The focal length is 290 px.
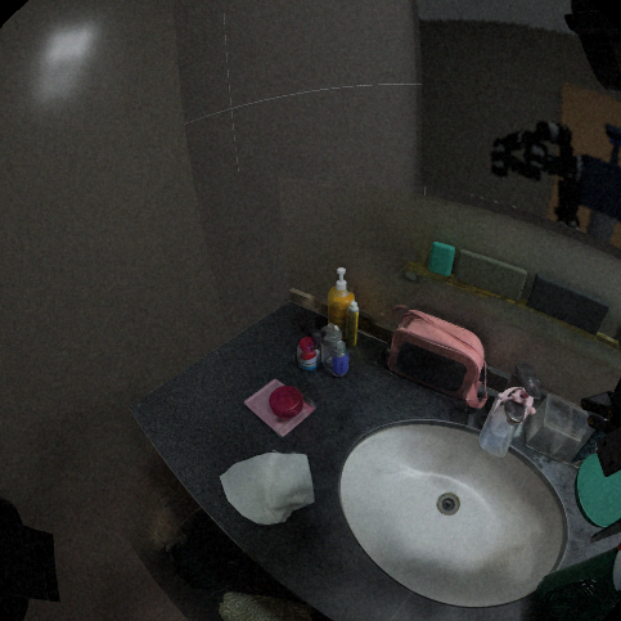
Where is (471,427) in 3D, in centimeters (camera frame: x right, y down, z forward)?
(34.7, 25.0, 52.6)

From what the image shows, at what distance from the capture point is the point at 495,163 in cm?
39.8

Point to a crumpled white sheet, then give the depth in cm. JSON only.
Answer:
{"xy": [266, 478], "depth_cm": 47.0}

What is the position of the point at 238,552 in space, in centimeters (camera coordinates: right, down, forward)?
(-27.5, 92.5, 82.0)

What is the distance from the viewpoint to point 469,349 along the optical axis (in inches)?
21.00

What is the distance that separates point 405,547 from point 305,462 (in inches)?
12.87

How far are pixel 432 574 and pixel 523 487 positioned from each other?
0.28m

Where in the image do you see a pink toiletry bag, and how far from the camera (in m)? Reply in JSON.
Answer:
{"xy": [430, 358], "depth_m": 0.579}

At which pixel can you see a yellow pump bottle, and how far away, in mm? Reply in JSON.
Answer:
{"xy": [341, 291], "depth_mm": 722}

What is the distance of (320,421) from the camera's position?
581 mm

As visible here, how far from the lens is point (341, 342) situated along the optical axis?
64.5 cm

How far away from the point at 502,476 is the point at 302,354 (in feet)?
1.92

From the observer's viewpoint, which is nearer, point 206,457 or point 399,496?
point 206,457

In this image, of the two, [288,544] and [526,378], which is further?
[526,378]

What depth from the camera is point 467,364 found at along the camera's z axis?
0.52 m

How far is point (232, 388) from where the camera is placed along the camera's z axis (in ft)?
2.17

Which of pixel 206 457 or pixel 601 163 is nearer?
pixel 601 163

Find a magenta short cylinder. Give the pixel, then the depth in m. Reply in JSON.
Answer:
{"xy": [278, 400], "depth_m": 0.591}

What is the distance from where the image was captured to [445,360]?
0.56m

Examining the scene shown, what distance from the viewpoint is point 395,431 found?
605 millimetres

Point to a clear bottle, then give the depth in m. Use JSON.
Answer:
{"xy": [332, 336], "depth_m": 0.658}

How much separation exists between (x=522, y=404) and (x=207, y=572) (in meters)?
1.19
